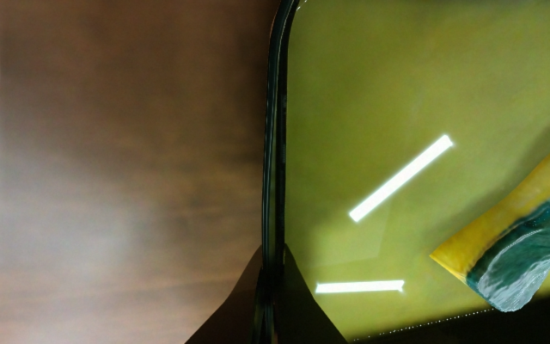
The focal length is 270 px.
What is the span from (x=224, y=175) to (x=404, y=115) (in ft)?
0.221

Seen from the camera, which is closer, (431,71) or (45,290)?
(431,71)

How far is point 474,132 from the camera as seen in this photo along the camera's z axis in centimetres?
10.3

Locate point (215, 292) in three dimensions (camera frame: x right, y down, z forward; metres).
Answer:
(-0.028, 0.057, 0.129)

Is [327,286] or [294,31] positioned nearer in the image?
[294,31]

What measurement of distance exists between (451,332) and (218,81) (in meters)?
0.188

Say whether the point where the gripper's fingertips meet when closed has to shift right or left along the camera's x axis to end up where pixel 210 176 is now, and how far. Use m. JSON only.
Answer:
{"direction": "left", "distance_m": 0.024}

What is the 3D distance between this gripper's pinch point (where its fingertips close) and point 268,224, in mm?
42

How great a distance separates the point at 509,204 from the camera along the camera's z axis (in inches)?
4.79

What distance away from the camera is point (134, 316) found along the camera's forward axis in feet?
0.410

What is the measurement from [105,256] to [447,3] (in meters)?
0.146

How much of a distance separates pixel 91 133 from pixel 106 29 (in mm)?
31

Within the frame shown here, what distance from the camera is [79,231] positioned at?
100mm

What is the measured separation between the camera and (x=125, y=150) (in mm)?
90

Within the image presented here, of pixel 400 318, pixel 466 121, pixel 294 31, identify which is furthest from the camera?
pixel 400 318

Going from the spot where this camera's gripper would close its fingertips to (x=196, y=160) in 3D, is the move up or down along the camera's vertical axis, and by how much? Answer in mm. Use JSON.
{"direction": "up", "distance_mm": 36}

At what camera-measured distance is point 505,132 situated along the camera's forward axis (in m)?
0.106

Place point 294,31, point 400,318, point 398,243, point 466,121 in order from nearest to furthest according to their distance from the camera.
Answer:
point 294,31 < point 466,121 < point 398,243 < point 400,318

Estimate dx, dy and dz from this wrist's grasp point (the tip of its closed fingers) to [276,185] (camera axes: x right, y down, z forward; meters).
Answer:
(0.001, -0.027, 0.007)

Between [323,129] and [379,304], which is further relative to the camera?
[379,304]

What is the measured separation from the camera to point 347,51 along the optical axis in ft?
0.259

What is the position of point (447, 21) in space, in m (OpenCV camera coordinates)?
(0.052, -0.045, 0.081)

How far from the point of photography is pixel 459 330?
0.160 meters

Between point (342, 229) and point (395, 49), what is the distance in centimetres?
6.8

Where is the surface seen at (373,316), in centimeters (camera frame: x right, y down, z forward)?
(5.3, 7.7, 14.5)

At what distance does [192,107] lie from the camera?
0.290 ft

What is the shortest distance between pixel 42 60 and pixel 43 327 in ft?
0.367
